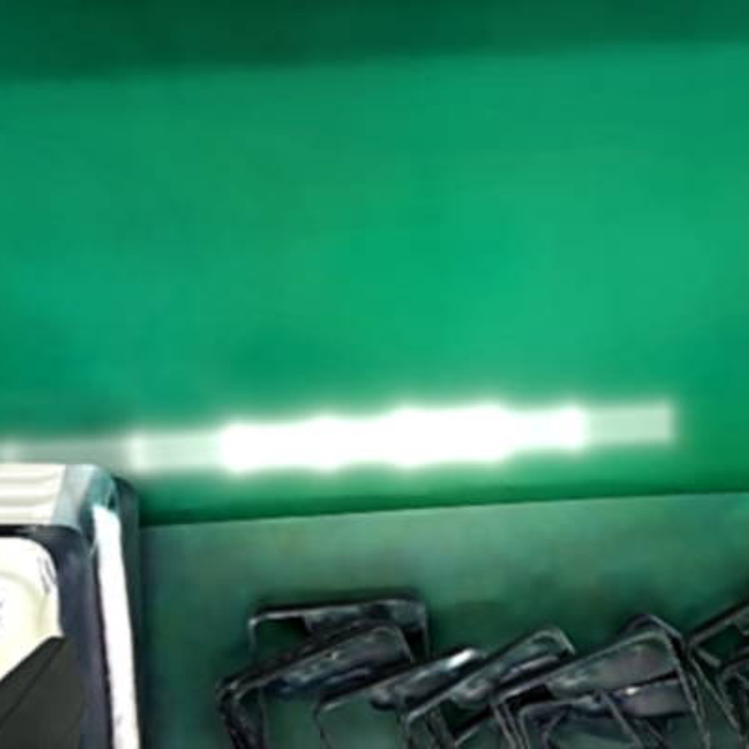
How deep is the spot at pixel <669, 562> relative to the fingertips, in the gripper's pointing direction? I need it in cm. 21.3 centimetres.
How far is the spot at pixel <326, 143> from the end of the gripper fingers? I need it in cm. 28.7 centimetres away.
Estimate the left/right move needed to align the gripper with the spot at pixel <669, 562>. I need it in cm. I'd say 11.3 centimetres to the right.
